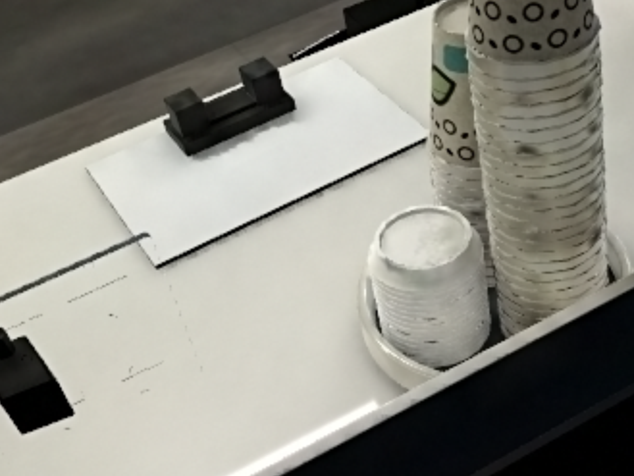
- What's the camera's distance to the spot at pixel (453, 116)?
- The spot at pixel (453, 116) sits about 81.1 cm away.
- What's the distance from my viewpoint to the spot at pixel (631, 473)?
- It's roughly 89.8 cm from the lens.
- Distance of the spot at pixel (291, 72) from the lens?
- 124.8 cm, roughly.
- If I'm looking through this camera, how far away is the flat white board at (251, 164)?
- That's 111.6 cm.
- Give me the depth of the spot at pixel (122, 332).
- Close to 96.8 cm.
- distance camera the spot at pixel (83, 228)
- Approximately 109.4 cm.
